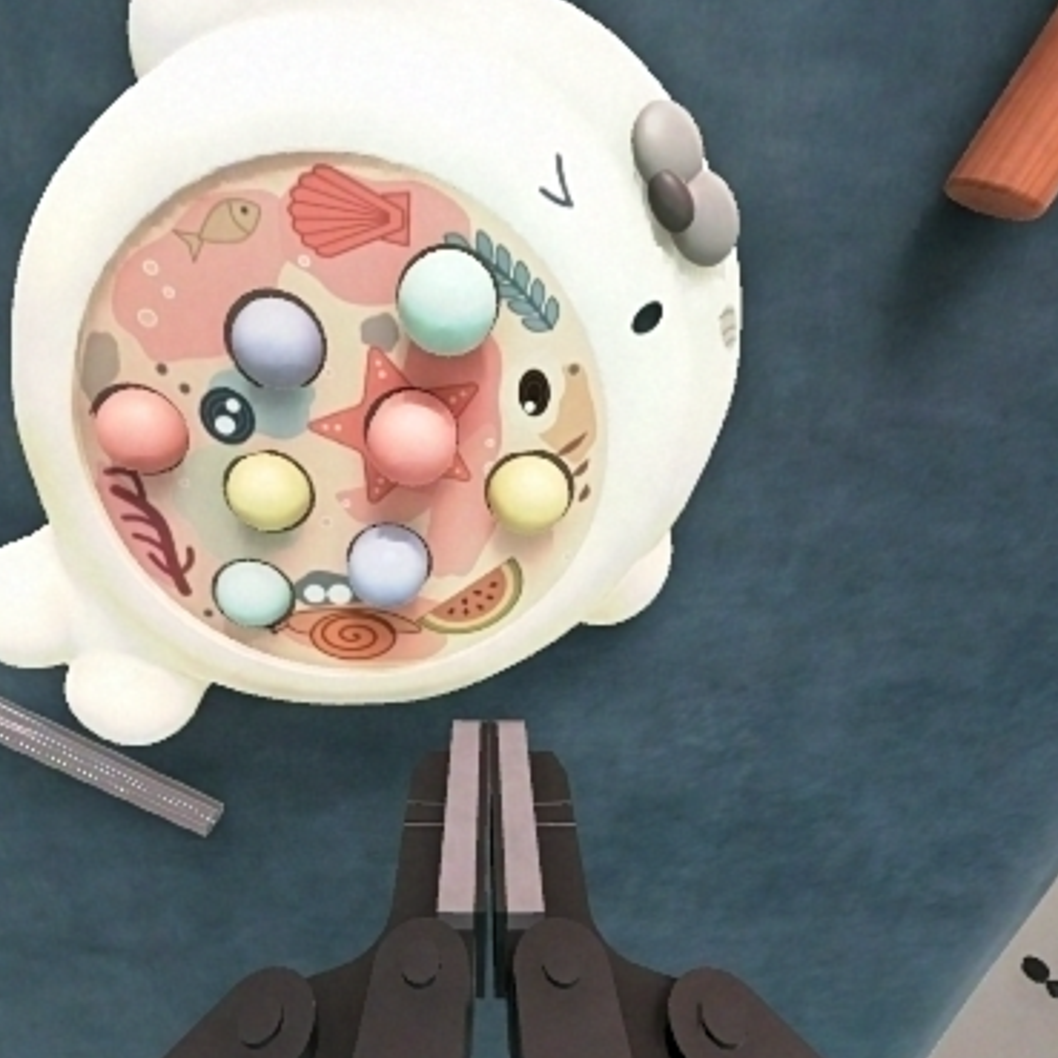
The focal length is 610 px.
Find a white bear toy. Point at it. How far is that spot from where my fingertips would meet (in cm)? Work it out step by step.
Where the fingertips would meet: at (489, 784), depth ≈ 11.4 cm
White bear toy: at (428, 322), depth ≈ 13.0 cm
Ahead = object depth − fingertip depth = 13.0 − 11.4 = 1.6 cm
Right of the fingertips ≈ -1.3 cm
Down from the fingertips ≈ -9.2 cm
Distance = √(ahead² + right² + down²) = √(1.6² + (-1.3)² + (-9.2)²) = 9.4 cm
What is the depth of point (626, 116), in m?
0.144
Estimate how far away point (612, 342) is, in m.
0.150
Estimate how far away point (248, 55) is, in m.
0.127
